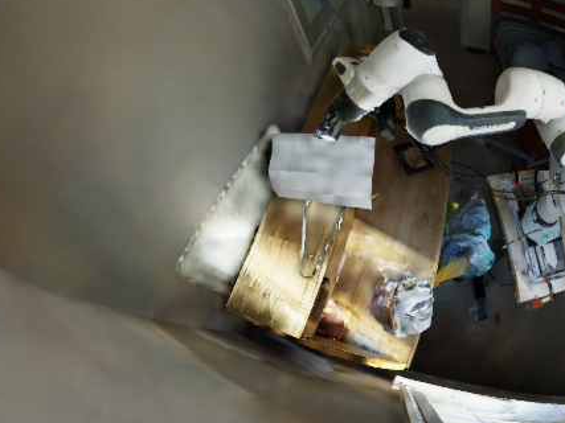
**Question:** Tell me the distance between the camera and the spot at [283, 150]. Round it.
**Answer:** 71 centimeters

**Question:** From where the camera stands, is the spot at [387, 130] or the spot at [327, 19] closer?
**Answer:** the spot at [387, 130]

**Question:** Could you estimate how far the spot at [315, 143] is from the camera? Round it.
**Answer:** 67 centimeters

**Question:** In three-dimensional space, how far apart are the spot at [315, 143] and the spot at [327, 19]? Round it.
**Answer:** 83 centimeters

